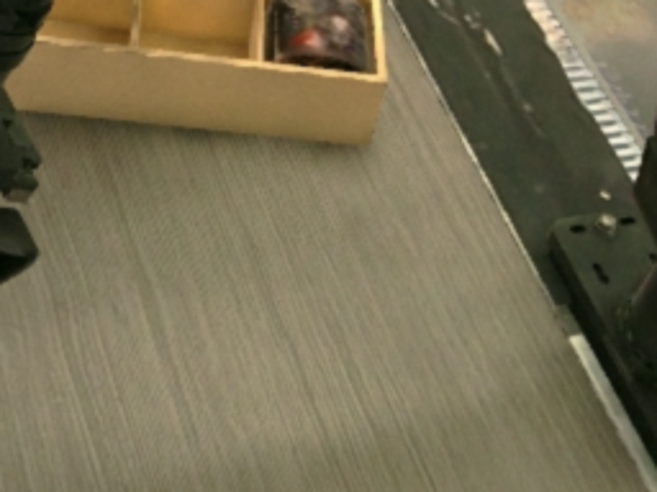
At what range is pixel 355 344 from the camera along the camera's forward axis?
67.7cm

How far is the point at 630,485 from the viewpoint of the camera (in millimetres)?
646

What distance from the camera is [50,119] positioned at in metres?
0.747

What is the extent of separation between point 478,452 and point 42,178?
0.975 ft

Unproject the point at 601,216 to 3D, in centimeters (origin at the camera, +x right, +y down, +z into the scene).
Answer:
(16.7, -1.8, 72.9)

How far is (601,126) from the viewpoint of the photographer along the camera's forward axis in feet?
2.729

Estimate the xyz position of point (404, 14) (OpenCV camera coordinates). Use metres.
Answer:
(0.055, -0.166, 0.867)

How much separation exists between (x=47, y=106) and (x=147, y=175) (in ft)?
0.249

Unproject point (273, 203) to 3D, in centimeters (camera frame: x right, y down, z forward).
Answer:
(-3.3, -2.5, 73.4)

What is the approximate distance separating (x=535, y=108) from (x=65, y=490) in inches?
16.21

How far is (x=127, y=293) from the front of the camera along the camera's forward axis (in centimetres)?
67.4

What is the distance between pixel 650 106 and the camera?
2.793 feet

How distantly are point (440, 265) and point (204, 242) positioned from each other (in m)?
0.141

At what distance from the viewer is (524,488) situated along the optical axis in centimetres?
63.5

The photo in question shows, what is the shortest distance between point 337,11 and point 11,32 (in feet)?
1.305

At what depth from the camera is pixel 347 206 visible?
74.3 centimetres

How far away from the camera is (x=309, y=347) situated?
2.200 feet
